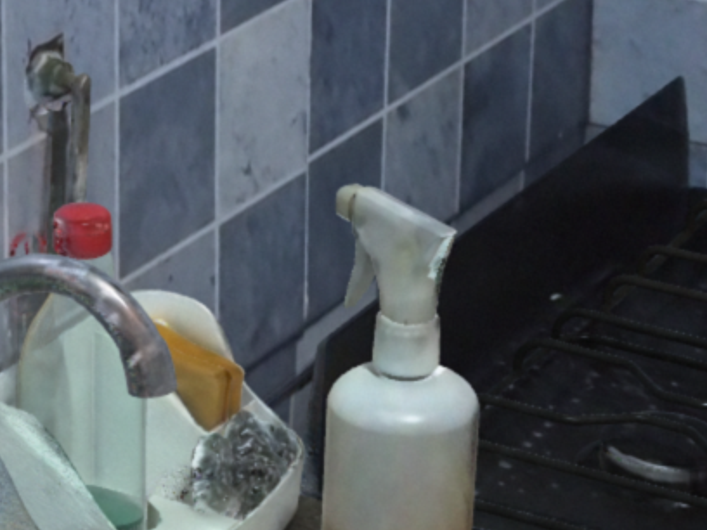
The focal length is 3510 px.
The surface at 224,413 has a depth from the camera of 1.94 meters.
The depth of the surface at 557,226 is 2.29 meters.
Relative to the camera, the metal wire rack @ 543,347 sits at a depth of 2.15 meters.
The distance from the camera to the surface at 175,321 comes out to 1.96 meters.
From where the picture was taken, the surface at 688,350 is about 2.25 meters away.
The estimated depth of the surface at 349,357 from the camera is 2.04 meters.
